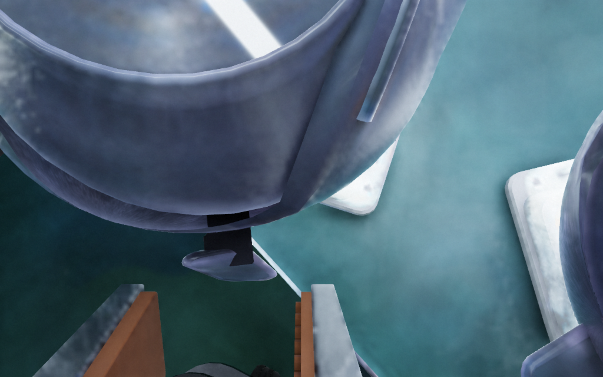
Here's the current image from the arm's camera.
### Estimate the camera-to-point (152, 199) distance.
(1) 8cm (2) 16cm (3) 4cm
1

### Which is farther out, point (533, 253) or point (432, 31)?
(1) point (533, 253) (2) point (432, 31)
1

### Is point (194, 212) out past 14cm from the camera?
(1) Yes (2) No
2

